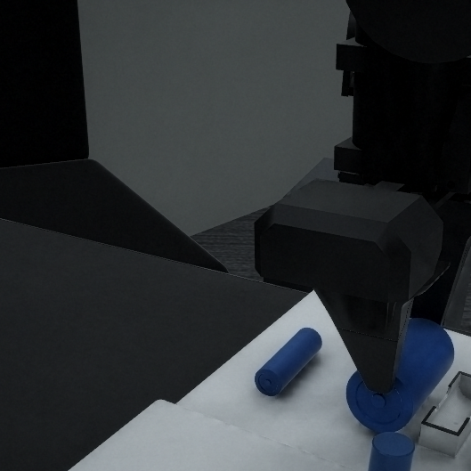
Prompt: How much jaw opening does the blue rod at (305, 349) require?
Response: About 0.015 meters.

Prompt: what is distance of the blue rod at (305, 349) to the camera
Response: About 0.481 meters.

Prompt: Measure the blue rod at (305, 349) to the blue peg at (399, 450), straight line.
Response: About 0.142 meters.

